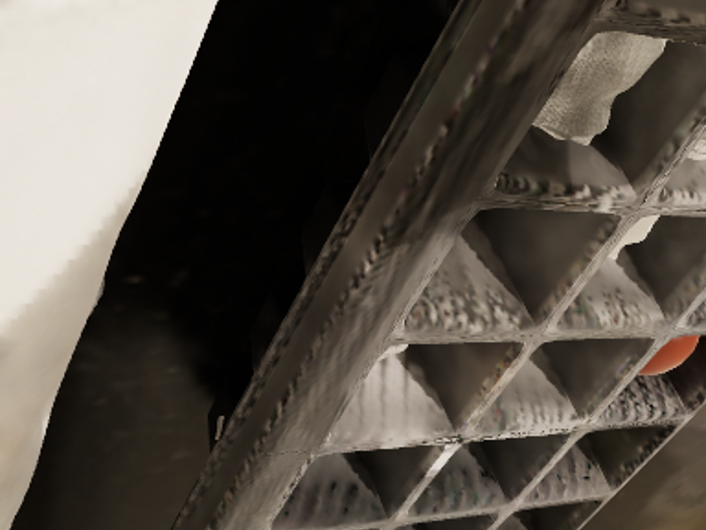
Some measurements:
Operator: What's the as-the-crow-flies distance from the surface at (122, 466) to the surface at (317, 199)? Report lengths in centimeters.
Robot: The surface at (122, 466) and the surface at (317, 199) sit about 8.1 centimetres from each other.
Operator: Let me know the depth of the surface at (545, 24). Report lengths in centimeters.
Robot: The range from the camera to the surface at (545, 24) is 10.9 centimetres.
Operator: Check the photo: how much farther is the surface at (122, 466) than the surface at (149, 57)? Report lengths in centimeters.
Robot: How much farther the surface at (122, 466) is than the surface at (149, 57) from the camera: 14.8 centimetres.
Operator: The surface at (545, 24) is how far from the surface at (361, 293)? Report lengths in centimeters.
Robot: The actual distance between the surface at (361, 293) and the surface at (545, 24) is close to 4.3 centimetres.
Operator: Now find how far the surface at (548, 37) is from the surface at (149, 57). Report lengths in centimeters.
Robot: A string stretched from the surface at (149, 57) to the surface at (548, 37) would measure 4.8 centimetres.
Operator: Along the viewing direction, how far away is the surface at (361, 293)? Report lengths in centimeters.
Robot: From where the picture was taken, the surface at (361, 293) is about 13.5 centimetres away.
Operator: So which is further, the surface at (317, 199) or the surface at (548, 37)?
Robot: Of the pair the surface at (317, 199) and the surface at (548, 37), the one farther out is the surface at (317, 199).
